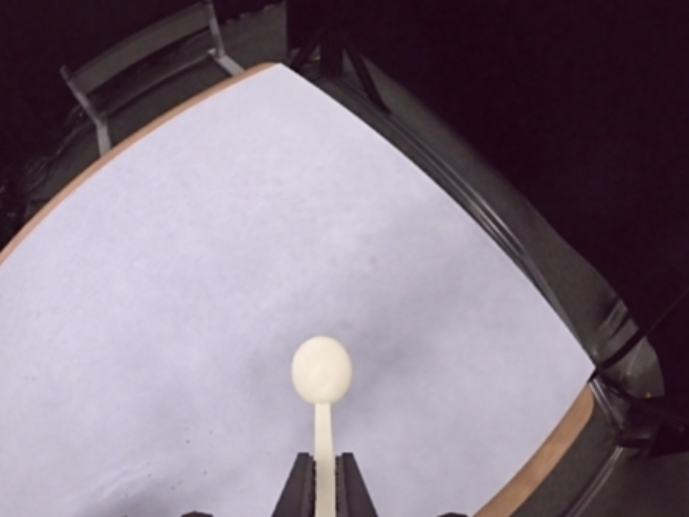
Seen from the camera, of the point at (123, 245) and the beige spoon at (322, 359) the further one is the point at (123, 245).
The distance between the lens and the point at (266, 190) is 27.1 centimetres.
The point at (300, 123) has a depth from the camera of 30.5 centimetres.
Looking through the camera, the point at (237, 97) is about 32.2 centimetres away.
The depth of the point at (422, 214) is 26.8 centimetres.
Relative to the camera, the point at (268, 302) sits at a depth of 23.2 centimetres.
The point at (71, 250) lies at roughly 23.9 centimetres from the camera.
